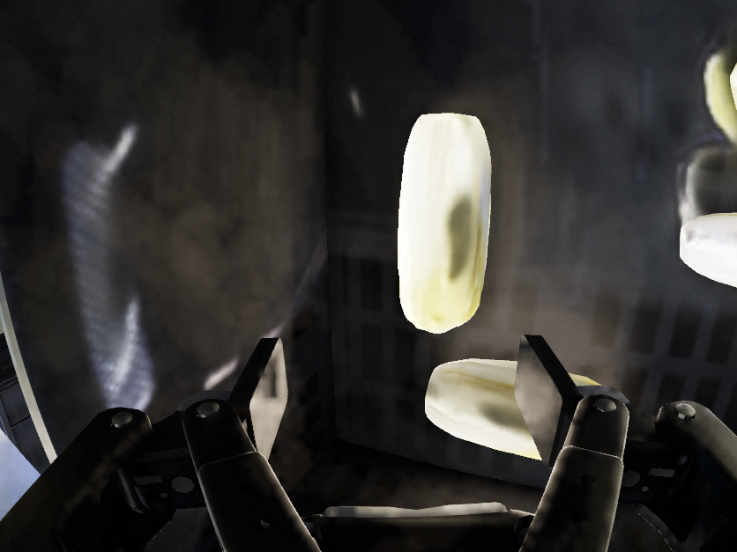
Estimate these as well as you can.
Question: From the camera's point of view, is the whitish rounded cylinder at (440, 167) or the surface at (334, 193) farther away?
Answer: surface at (334, 193)

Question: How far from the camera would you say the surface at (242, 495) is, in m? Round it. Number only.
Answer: 0.06

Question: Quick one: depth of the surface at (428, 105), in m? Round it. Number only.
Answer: 0.25

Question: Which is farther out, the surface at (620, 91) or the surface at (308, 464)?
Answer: surface at (308, 464)

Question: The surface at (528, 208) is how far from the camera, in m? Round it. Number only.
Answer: 0.24

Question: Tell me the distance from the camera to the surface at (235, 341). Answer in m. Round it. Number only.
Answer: 0.22

